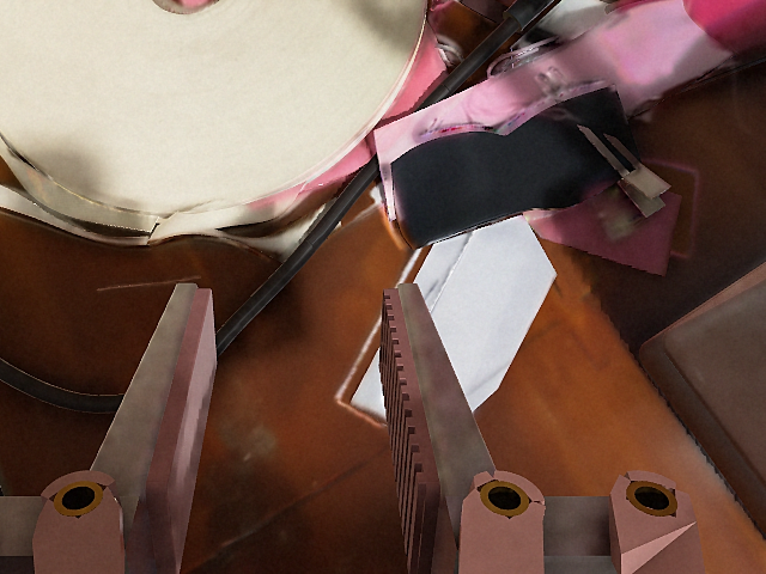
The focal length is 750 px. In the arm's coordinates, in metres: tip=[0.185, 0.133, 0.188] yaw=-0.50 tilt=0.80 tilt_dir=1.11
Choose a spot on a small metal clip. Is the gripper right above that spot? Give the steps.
Small metal clip: pixel (648, 199)
Where the gripper would land: (311, 391)
Error right in the picture: about 0.113 m
Error up in the picture: about 0.064 m
Picture right, in the arm's axes = (cos(yaw), sin(yaw)) = (cos(-0.50), sin(-0.50)) = (0.878, -0.479)
Picture up, in the arm's axes = (-sin(yaw), cos(yaw)) = (0.479, 0.878)
Move = error right * picture right + error up * picture up = 0.113 * (0.878, -0.479) + 0.064 * (0.479, 0.878) = (0.130, 0.002) m
New position = tip + move = (0.185, 0.133) + (0.130, 0.002) = (0.315, 0.135) m
Distance to move = sqrt(0.130^2 + 0.002^2) = 0.130 m
Lined up (within 0.02 m)? 0.130 >= 0.02, so no
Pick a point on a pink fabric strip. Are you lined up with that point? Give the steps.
Pink fabric strip: pixel (661, 66)
Where the gripper would land: (311, 391)
Error right in the picture: about 0.122 m
Error up in the picture: about 0.112 m
Picture right, in the arm's axes = (cos(yaw), sin(yaw)) = (cos(-0.50), sin(-0.50)) = (0.878, -0.479)
Picture up, in the arm's axes = (-sin(yaw), cos(yaw)) = (0.479, 0.878)
Move = error right * picture right + error up * picture up = 0.122 * (0.878, -0.479) + 0.112 * (0.479, 0.878) = (0.161, 0.040) m
New position = tip + move = (0.185, 0.133) + (0.161, 0.040) = (0.346, 0.173) m
Distance to move = sqrt(0.161^2 + 0.040^2) = 0.166 m
Lined up (within 0.02 m)? 0.166 >= 0.02, so no
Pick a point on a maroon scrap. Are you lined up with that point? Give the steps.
Maroon scrap: pixel (616, 234)
Where the gripper would land: (311, 391)
Error right in the picture: about 0.102 m
Error up in the picture: about 0.053 m
Picture right, in the arm's axes = (cos(yaw), sin(yaw)) = (cos(-0.50), sin(-0.50)) = (0.878, -0.479)
Picture up, in the arm's axes = (-sin(yaw), cos(yaw)) = (0.479, 0.878)
Move = error right * picture right + error up * picture up = 0.102 * (0.878, -0.479) + 0.053 * (0.479, 0.878) = (0.115, -0.002) m
New position = tip + move = (0.185, 0.133) + (0.115, -0.002) = (0.300, 0.131) m
Distance to move = sqrt(0.115^2 + (-0.002)^2) = 0.115 m
Lined up (within 0.02 m)? 0.115 >= 0.02, so no
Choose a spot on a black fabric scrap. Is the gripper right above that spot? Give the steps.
Black fabric scrap: pixel (480, 191)
Where the gripper would land: (311, 391)
Error right in the picture: about 0.057 m
Error up in the picture: about 0.067 m
Picture right, in the arm's axes = (cos(yaw), sin(yaw)) = (cos(-0.50), sin(-0.50)) = (0.878, -0.479)
Picture up, in the arm's axes = (-sin(yaw), cos(yaw)) = (0.479, 0.878)
Move = error right * picture right + error up * picture up = 0.057 * (0.878, -0.479) + 0.067 * (0.479, 0.878) = (0.082, 0.032) m
New position = tip + move = (0.185, 0.133) + (0.082, 0.032) = (0.267, 0.165) m
Distance to move = sqrt(0.082^2 + 0.032^2) = 0.088 m
Lined up (within 0.02 m)? 0.088 >= 0.02, so no
